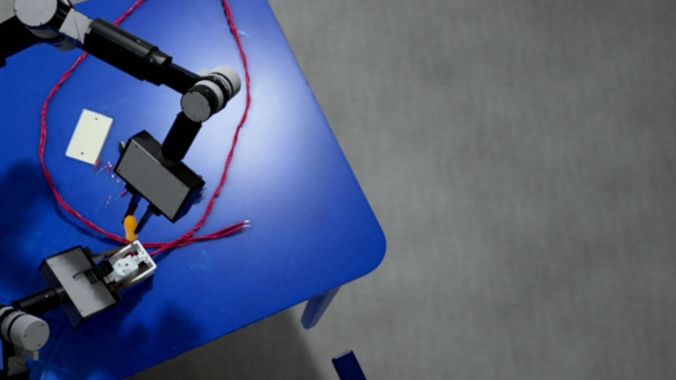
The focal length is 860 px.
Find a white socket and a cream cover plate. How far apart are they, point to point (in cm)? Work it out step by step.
White socket: at (124, 271), depth ≈ 169.5 cm
Cream cover plate: at (84, 142), depth ≈ 182.4 cm
Difference in the image plane ≈ 29.1 cm
Depth difference = 182.4 − 169.5 = 12.9 cm
Total distance = √(difference in the image plane² + depth difference²) = √(29.1² + 12.9²) = 31.8 cm
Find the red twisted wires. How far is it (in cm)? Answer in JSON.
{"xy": [200, 223], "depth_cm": 179.8}
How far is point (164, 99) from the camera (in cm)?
188.2
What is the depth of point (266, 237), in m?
1.810
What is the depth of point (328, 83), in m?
2.795
